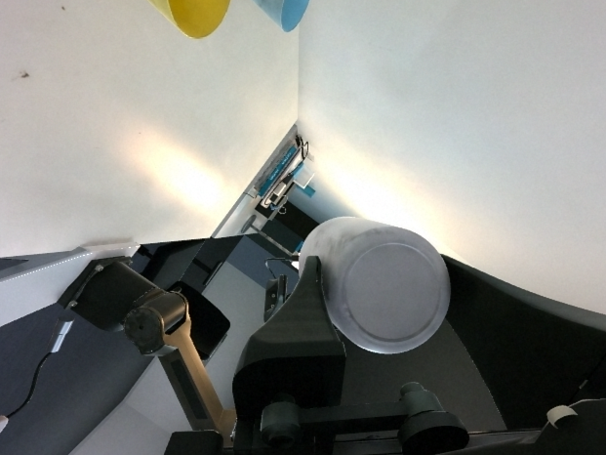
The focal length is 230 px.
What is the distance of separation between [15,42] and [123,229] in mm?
319

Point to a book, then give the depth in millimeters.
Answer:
(282, 165), 1046 millimeters

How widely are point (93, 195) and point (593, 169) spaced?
2.553ft

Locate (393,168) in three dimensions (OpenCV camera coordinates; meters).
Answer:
(0.316, -0.204, 0.808)

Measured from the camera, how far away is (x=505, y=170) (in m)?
0.499

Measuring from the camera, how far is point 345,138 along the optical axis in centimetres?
83.9

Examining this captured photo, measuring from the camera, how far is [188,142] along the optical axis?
444 mm

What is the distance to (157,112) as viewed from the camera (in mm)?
340

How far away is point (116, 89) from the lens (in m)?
0.270

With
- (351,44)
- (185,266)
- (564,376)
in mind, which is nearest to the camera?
(564,376)

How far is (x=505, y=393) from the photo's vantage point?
0.263 feet

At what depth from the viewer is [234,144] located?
61.7 centimetres

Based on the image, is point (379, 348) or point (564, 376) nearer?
point (564, 376)

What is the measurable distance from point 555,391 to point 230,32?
49.0 cm

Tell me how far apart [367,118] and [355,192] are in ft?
2.320

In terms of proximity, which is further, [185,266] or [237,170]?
[185,266]

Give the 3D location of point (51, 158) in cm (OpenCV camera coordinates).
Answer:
(-27.2, -7.4, 25.8)

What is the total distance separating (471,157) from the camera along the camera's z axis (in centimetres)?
53.1
